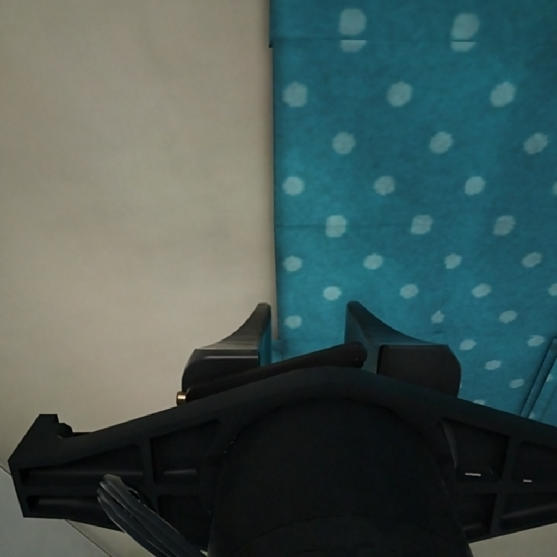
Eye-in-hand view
<question>What's nearer the camera in this picture, the spot at 474,18 or the spot at 491,235?</question>
<answer>the spot at 474,18</answer>
<question>What's nearer the camera in this picture, the spot at 401,87 or the spot at 542,332?</question>
<answer>the spot at 401,87</answer>
<question>What's nearer the camera in this picture, the spot at 495,240 or the spot at 506,525?</question>
<answer>the spot at 506,525</answer>
<question>How far away does the spot at 194,31 sit from the point where this was shot? Write numbers in words.</question>
<answer>one hundred sixty-two millimetres</answer>
<question>Please estimate how far the spot at 506,525 lies from the spot at 194,31. Write numbers in words.</question>
<answer>one hundred seventy-six millimetres</answer>
<question>What's the length of the vector from the spot at 542,332 to the spot at 401,87? Write numbers in words.</question>
<answer>one hundred fifty-six millimetres</answer>
